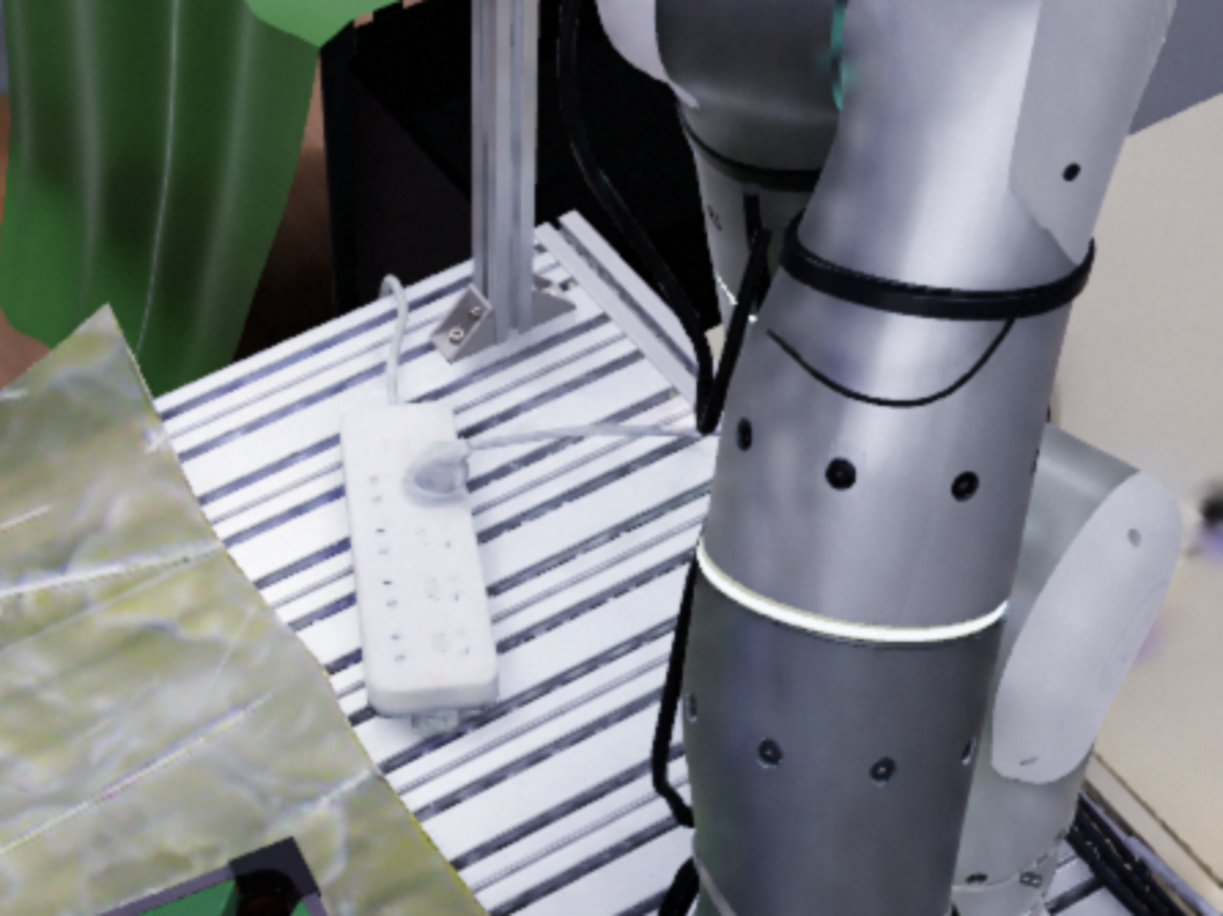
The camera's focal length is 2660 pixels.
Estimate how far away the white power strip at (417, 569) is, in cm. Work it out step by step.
Actual size ≈ 7.7 cm
Opposite edges: (353, 576), (479, 563)
Size in the image = √((479 - 353)² + (576 - 563)²) = 127 px
Distance from the camera = focal length × actual size / size in the image = 2660 × 7.7 / 127 = 161.3 cm
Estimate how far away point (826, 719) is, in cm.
83.5
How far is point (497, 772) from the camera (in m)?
1.56
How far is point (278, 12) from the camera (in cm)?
209.6
